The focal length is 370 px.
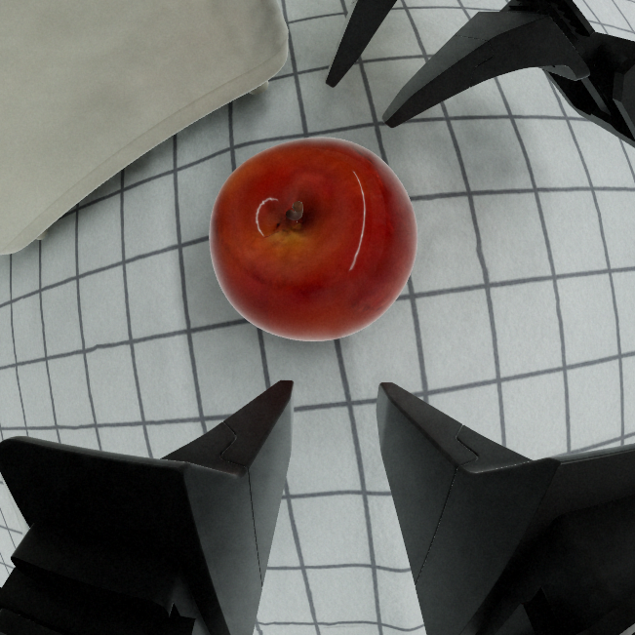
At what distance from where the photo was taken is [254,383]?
0.184m

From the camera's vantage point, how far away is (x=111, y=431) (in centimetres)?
19.5

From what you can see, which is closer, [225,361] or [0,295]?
[225,361]

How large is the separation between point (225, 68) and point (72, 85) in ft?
0.225

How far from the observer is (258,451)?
0.201ft

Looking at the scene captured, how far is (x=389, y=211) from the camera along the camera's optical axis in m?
0.111

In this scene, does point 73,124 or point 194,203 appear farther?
point 194,203

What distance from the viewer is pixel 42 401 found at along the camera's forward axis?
0.671 ft

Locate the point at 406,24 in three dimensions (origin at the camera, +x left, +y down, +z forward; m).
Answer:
(-0.054, -0.184, 0.178)

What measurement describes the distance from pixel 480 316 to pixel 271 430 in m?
0.135

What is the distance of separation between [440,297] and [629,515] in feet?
0.477

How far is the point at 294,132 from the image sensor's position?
18.5 cm

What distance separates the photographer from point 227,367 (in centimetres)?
18.6

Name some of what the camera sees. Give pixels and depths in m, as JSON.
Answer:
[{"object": "red apple", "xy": [326, 220], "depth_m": 0.110}]

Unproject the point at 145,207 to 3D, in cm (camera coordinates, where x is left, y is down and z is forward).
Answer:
(10.1, -6.6, 19.7)

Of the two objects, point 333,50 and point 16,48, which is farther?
point 333,50

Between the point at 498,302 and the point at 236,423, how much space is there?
147 millimetres

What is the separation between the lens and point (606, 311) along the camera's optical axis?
15.9 centimetres
